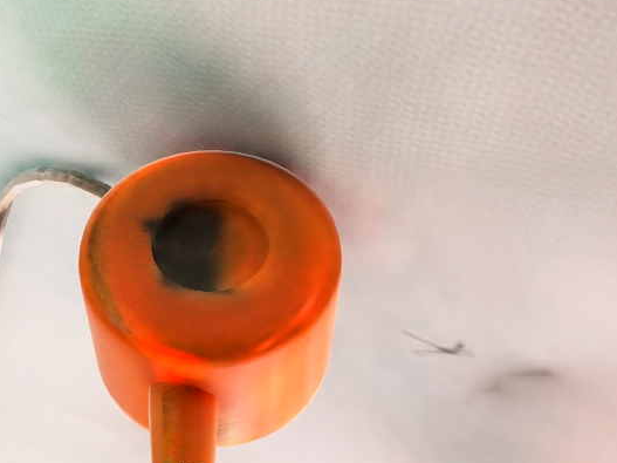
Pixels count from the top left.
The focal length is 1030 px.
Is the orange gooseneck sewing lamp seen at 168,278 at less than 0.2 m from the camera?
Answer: yes
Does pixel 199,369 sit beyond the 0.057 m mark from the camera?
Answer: yes
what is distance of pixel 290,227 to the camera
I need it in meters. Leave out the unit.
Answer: 0.152
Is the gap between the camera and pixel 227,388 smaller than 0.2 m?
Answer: yes
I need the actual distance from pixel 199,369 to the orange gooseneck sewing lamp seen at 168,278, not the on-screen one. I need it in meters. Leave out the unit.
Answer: 0.014
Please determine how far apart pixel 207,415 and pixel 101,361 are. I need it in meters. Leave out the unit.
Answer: 0.023
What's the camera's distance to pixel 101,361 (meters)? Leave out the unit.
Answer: 0.156
